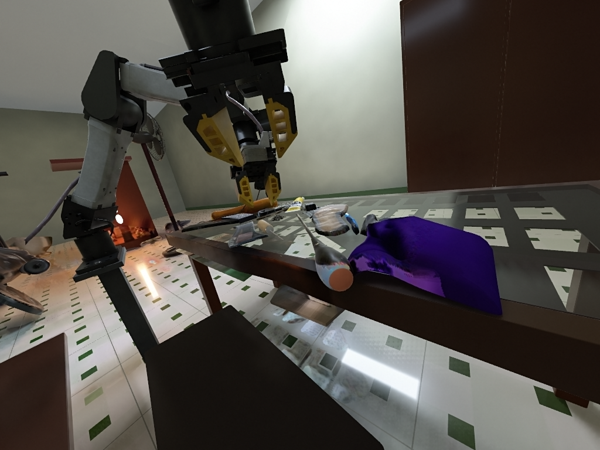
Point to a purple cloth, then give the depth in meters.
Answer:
(428,265), 0.163 meters

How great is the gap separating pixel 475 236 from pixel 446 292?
0.332 ft

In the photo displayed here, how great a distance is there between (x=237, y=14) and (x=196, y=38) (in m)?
0.034

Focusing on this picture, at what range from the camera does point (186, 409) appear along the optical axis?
299 millimetres

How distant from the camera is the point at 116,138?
0.417 meters

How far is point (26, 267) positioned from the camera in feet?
3.782

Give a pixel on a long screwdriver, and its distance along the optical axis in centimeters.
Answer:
[333,268], 18.0 centimeters

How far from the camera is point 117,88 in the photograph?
0.379 meters

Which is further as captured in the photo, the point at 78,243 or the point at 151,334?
the point at 151,334

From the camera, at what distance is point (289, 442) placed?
24.0 cm

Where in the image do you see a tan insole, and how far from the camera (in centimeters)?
(323, 218), 41.9 centimeters

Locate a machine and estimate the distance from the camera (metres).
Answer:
(6, 296), 0.965 metres

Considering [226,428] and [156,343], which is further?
[156,343]

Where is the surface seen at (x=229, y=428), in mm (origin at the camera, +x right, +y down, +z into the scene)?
(-97, 283, 266)

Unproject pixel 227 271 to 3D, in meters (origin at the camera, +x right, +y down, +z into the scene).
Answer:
(-0.161, 0.103, 0.423)

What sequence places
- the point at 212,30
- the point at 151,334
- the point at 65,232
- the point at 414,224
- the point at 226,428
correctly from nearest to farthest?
1. the point at 212,30
2. the point at 414,224
3. the point at 226,428
4. the point at 65,232
5. the point at 151,334

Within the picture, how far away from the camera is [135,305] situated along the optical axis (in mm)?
534

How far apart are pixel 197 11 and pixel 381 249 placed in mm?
243

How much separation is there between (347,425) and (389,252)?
0.762ft

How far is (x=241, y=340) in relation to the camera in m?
0.411

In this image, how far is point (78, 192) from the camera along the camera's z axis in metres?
0.430
